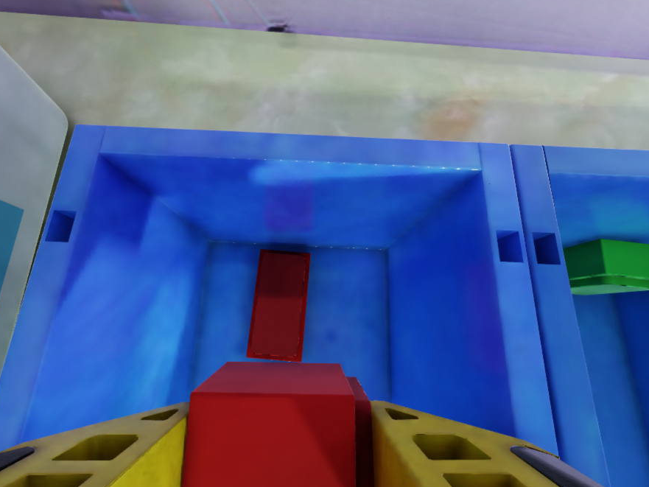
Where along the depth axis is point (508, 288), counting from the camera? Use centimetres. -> 9 cm or so.
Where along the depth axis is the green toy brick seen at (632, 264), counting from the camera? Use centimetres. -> 16 cm or so.
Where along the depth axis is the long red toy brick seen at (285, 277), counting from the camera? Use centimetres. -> 17 cm or so.
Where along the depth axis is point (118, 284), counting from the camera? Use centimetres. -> 11 cm or so.
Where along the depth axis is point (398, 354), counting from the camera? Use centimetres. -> 17 cm or so.
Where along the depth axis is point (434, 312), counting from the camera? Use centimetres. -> 13 cm or so.
